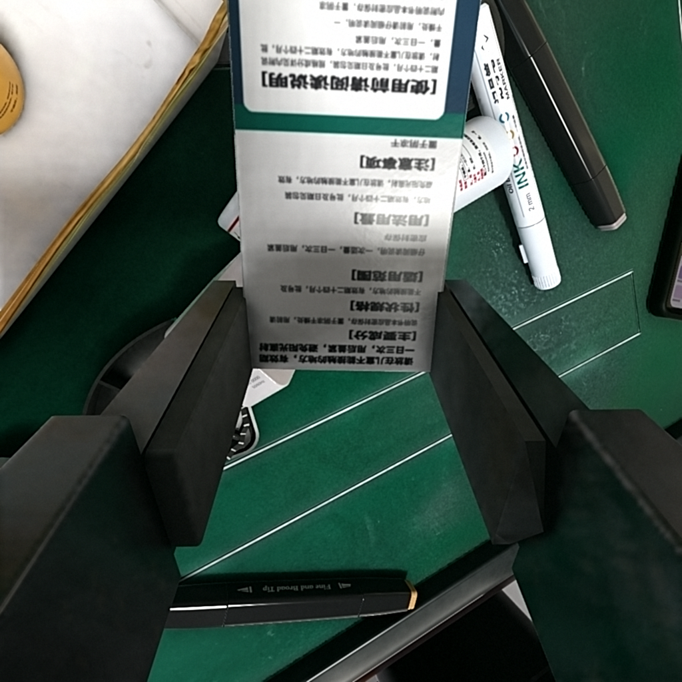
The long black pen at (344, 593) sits 0.22 m from the camera.
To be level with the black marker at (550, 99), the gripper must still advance 0.18 m.
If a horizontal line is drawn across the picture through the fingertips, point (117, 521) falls below it.
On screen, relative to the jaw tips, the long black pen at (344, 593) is lower.
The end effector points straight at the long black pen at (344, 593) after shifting 0.00 m to the right and 0.20 m down.
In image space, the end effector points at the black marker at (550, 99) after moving up.
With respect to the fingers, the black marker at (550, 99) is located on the right.
